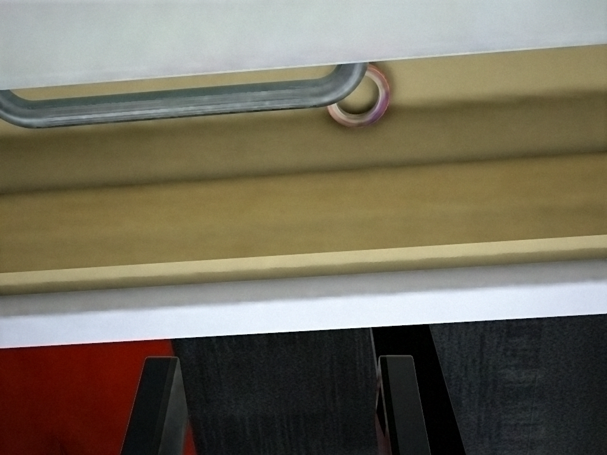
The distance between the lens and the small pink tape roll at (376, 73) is 346 mm.
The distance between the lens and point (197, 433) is 1288 mm.
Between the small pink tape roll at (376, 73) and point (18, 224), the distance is 213 mm.
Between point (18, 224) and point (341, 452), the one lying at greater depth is point (341, 452).
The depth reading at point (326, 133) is 371 mm.
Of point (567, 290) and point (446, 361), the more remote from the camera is point (446, 361).
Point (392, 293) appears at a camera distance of 289 mm.
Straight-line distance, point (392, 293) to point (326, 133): 121 mm.
